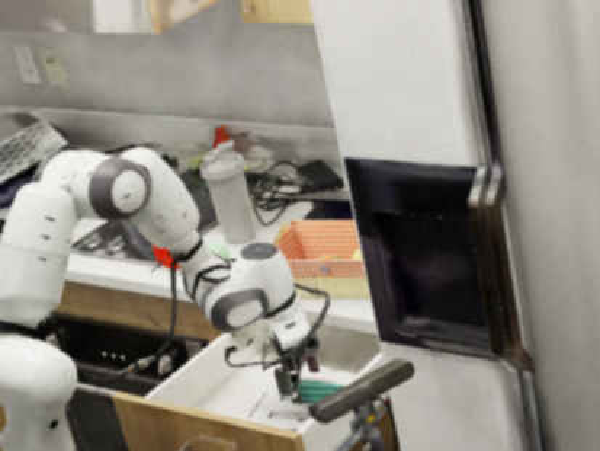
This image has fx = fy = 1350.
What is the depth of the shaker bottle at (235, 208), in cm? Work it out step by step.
True span: about 8.0 cm
Edges: (216, 214), (251, 205)
Apparent span = sqrt((251 - 216)^2 + (214 - 205)^2) = 36 px
Depth = focal length * true span / apparent span = 1350 * 8.0 / 36 = 300.0 cm
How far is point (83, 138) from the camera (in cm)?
382.3
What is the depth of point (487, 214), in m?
2.065
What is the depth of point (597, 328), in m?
2.121
